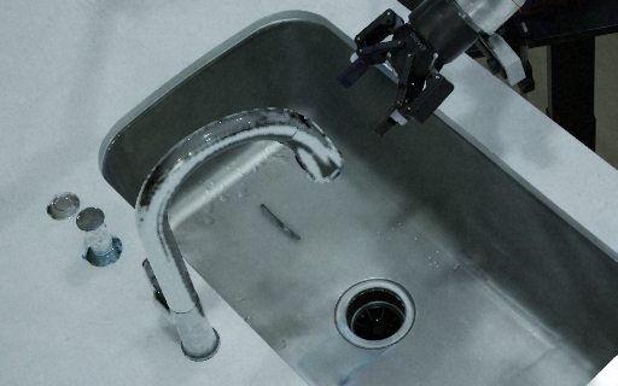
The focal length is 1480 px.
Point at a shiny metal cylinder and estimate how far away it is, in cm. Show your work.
Pixel: (94, 223)
Endpoints: (84, 235), (106, 224)
Size in pixels = √((106 - 84)² + (235 - 224)²) = 25 px
Actual size ≈ 3.1 cm
Depth = focal length × actual size / size in pixels = 1480 × 3.1 / 25 = 183.5 cm
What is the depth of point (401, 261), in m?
2.211
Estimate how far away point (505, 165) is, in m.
1.995
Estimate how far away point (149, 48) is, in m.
2.189
